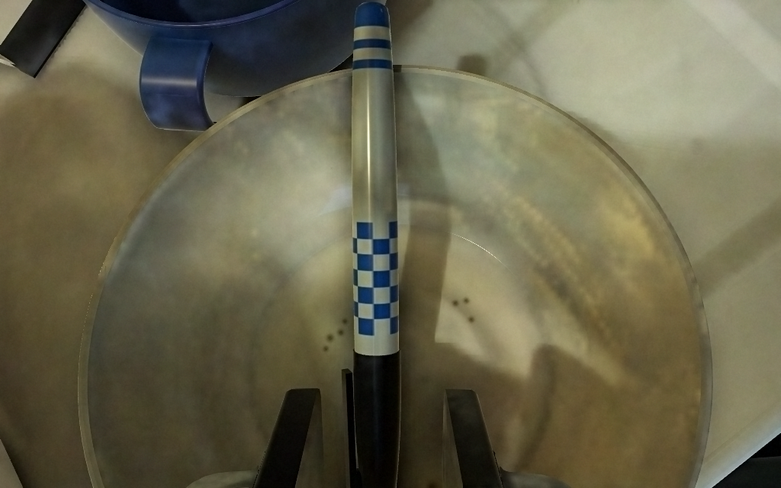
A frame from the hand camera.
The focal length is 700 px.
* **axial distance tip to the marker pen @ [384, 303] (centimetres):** 3.6
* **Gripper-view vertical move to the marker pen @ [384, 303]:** up
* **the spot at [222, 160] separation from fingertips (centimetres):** 8.3
